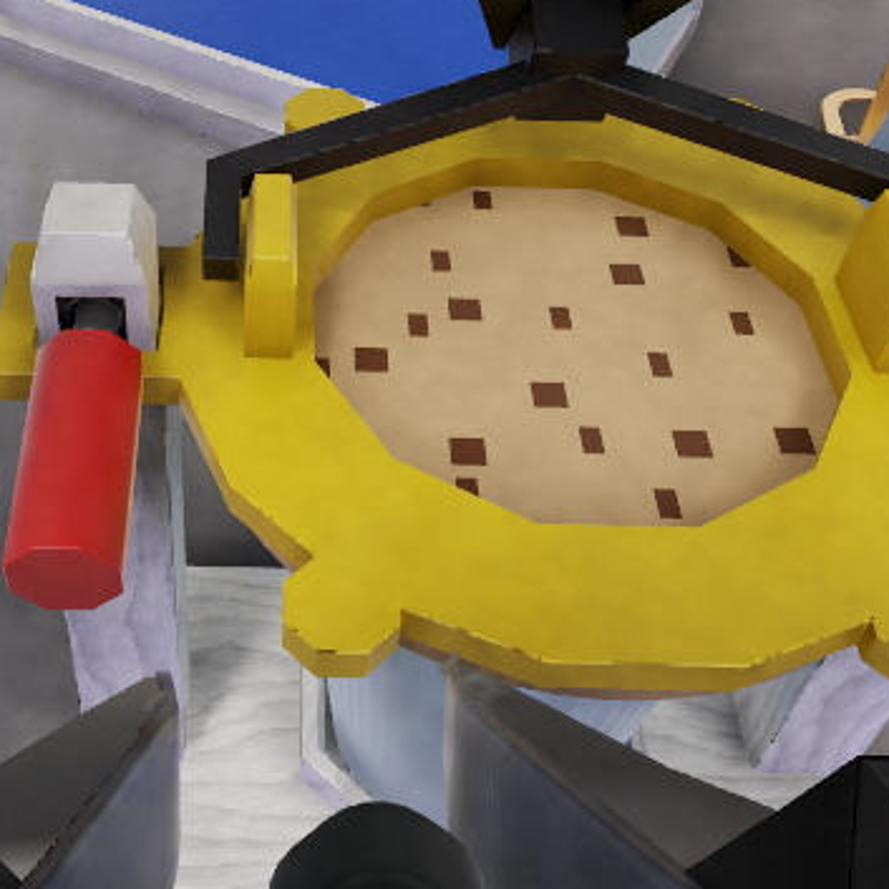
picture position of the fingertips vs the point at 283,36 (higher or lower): Lower.
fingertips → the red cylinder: 1.6 in.
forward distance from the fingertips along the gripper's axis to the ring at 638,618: 0.9 in.
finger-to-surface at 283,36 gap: 13.4 in.
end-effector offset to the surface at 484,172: 1.3 in right, then 2.1 in up, then 3.8 in forward.
